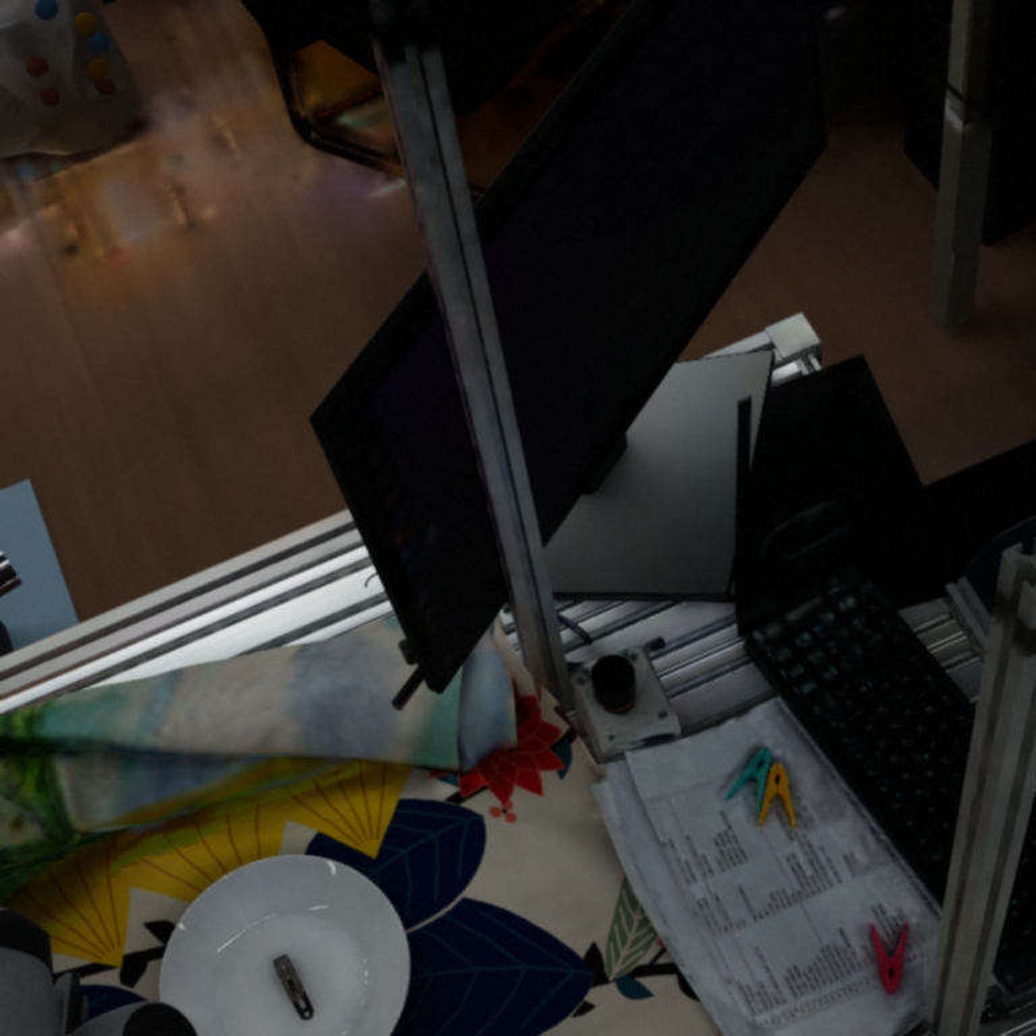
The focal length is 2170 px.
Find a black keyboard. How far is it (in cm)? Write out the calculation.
Pixel: (892, 766)
Endpoints: (839, 776), (958, 686)
Apparent span = √((958 - 839)² + (776 - 686)²) = 149 px
Actual span ≈ 13.1 cm
Distance from the camera = focal length · actual span / apparent span = 2170 · 13.1 / 149 = 190.8 cm
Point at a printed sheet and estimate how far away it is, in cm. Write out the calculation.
Pixel: (835, 874)
Endpoints: (701, 920), (881, 832)
Apparent span = √((881 - 701)² + (920 - 832)²) = 200 px
Actual span ≈ 16.5 cm
Distance from the camera = focal length · actual span / apparent span = 2170 · 16.5 / 200 = 179.0 cm
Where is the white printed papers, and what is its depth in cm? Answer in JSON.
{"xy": [613, 807], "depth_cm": 175.5}
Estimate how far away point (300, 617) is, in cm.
192.5
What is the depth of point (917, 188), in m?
3.012
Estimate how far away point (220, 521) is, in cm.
286.5
